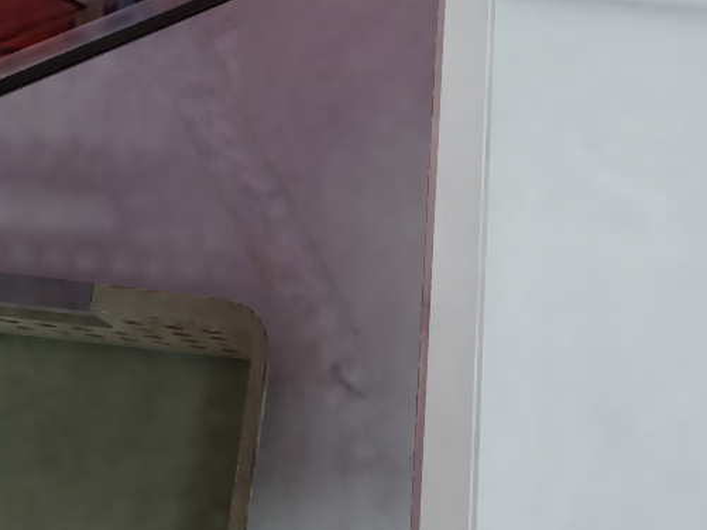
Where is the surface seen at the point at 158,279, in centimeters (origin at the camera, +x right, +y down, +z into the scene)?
(-9.0, 0.8, 36.8)

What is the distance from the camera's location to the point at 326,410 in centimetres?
35.3

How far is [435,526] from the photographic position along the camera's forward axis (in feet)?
0.214

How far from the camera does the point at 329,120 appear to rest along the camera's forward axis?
15.18 inches

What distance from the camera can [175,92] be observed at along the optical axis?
1.276 feet

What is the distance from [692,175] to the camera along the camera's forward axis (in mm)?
159

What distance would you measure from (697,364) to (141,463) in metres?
0.268

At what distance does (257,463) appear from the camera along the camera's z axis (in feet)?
1.142

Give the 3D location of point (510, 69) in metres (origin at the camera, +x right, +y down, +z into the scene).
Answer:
(0.036, -0.044, 0.164)

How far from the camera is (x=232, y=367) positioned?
14.00 inches

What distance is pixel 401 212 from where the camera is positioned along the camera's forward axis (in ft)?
1.229

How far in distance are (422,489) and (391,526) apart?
0.294 m

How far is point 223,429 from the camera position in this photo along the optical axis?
1.146 ft

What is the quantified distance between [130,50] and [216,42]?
0.043 meters

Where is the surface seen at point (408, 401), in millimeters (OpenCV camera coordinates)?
(29, 66, 353)
